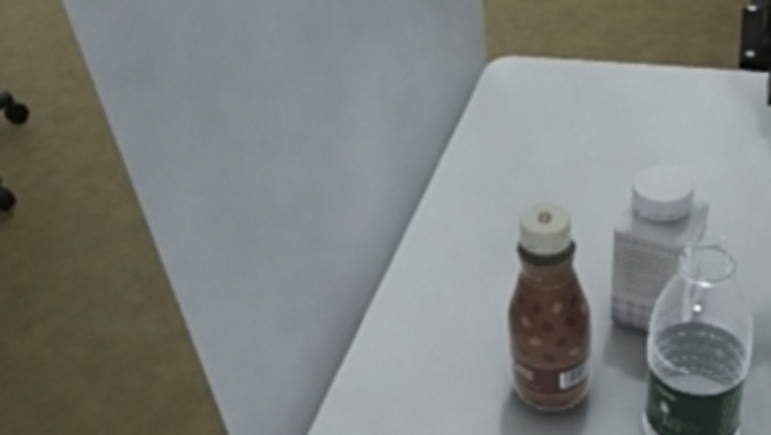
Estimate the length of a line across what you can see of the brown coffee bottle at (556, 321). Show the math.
Real span ≈ 5.6 cm
Edge pixels: (506, 321), (591, 321)
Span in pixels = 591 - 506 = 85 px
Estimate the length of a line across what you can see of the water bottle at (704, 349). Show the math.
Real span ≈ 5.9 cm
Edge pixels: (647, 342), (749, 356)
Span in pixels = sqrt((749 - 647)^2 + (356 - 342)^2) = 103 px
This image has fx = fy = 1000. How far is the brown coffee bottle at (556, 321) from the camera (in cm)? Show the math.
Distance from the camera = focal length * real span / span in pixels = 1000 * 5.6 / 85 = 65.9 cm
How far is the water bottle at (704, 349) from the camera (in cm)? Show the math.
Distance from the camera = focal length * real span / span in pixels = 1000 * 5.9 / 103 = 57.3 cm
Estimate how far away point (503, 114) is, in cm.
99.8
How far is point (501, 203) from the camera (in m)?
0.897
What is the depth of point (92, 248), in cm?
214.7
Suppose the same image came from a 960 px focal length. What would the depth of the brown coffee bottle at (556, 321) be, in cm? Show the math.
Distance from the camera = focal length * real span / span in pixels = 960 * 5.6 / 85 = 63.2 cm
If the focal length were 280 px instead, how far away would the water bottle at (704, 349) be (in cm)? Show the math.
Distance from the camera = focal length * real span / span in pixels = 280 * 5.9 / 103 = 16.0 cm
